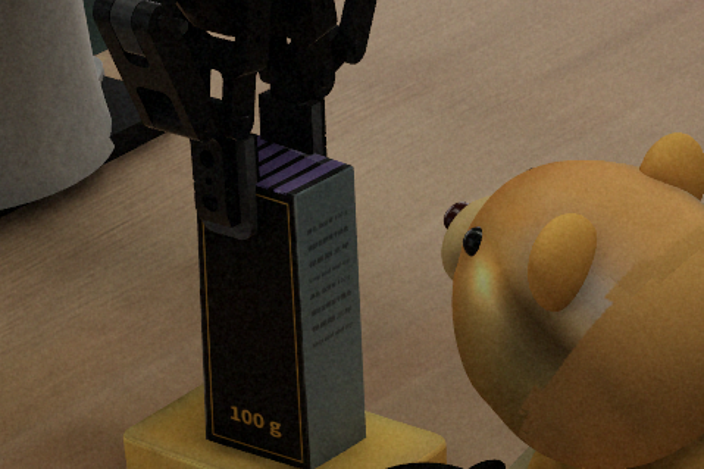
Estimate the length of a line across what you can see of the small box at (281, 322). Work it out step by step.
Physical size: about 11.1 cm
Edge pixels: (274, 142), (287, 464)
Size in pixels = sqrt((287 - 274)^2 + (464 - 142)^2) = 322 px
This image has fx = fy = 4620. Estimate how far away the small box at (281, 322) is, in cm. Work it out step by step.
Depth = focal length * physical size / size in pixels = 4620 * 11.1 / 322 = 159.3 cm
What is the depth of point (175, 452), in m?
1.604
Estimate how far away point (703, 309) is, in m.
1.367
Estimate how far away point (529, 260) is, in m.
1.361
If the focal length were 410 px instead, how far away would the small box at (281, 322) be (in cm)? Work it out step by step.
Depth = focal length * physical size / size in pixels = 410 * 11.1 / 322 = 14.1 cm
